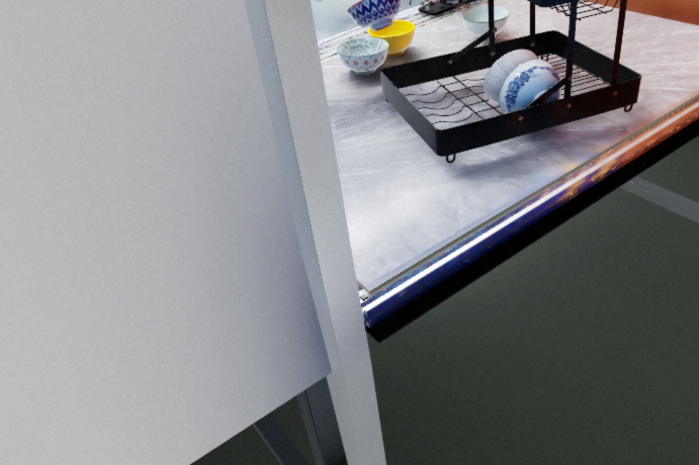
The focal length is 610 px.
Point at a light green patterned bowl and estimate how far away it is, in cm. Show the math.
Pixel: (368, 56)
Opposite edges: (339, 56), (386, 56)
Size in pixels = 386 − 339 = 47 px
Physical size ≈ 10.4 cm
Depth = focal length × physical size / size in pixels = 610 × 10.4 / 47 = 135.0 cm
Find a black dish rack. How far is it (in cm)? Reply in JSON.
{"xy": [599, 68], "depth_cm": 119.8}
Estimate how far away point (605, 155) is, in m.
1.058
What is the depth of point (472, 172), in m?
1.019
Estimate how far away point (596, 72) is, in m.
1.210
